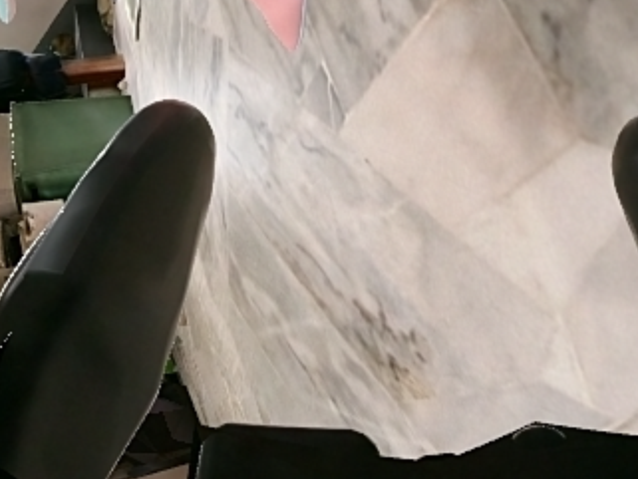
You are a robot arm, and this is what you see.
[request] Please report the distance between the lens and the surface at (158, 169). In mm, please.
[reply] Roughly 82mm
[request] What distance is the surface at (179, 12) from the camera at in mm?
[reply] Roughly 1437mm
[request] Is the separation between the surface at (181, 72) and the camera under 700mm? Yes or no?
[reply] No
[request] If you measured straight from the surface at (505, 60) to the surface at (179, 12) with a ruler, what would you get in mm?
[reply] Roughly 1193mm
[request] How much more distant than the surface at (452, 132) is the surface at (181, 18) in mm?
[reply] Roughly 852mm
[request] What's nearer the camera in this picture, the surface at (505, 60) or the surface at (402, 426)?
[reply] The surface at (505, 60)
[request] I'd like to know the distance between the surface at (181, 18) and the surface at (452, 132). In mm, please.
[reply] Roughly 1104mm
